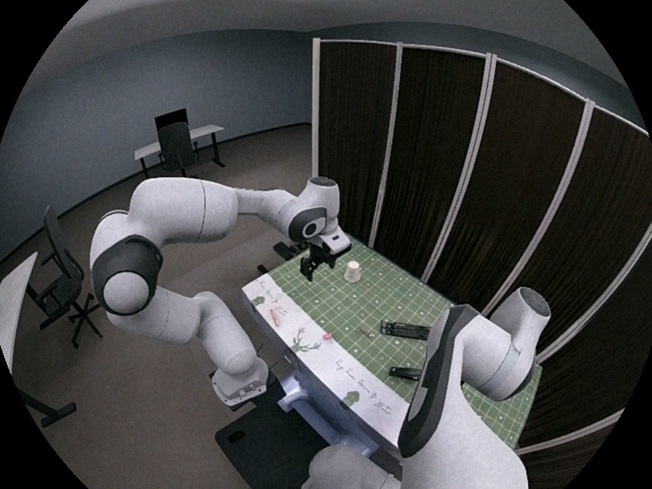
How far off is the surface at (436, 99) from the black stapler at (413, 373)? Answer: It's about 121.7 cm.
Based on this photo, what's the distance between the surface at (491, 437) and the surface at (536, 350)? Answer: Around 128.1 cm.
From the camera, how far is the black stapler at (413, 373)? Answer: Depth: 71.1 cm.
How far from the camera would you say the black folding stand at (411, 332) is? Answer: Depth: 88.4 cm.
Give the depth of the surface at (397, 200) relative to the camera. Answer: It's 141.1 cm away.
